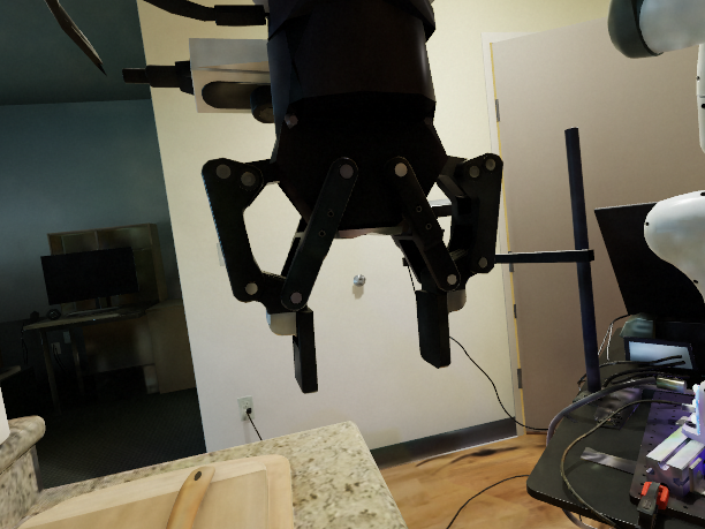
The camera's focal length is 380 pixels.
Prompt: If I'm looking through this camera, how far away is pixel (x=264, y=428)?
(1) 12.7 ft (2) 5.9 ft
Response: 2

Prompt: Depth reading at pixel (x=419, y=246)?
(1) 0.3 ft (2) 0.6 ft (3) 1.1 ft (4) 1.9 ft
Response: 2

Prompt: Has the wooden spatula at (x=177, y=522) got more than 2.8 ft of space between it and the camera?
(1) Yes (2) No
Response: 2

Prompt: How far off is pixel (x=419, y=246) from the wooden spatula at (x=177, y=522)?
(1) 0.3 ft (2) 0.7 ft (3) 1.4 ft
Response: 3

